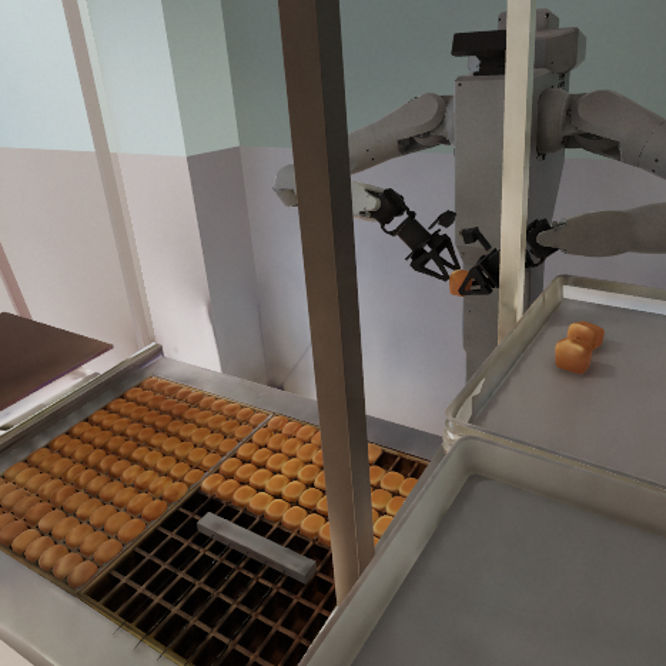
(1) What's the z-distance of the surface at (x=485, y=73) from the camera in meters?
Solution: It's 1.35 m away.
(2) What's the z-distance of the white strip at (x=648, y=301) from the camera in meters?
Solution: It's 1.25 m away.
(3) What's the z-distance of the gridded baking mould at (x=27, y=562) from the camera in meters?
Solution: It's 1.34 m away.
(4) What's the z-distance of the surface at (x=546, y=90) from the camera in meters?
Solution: It's 1.39 m away.
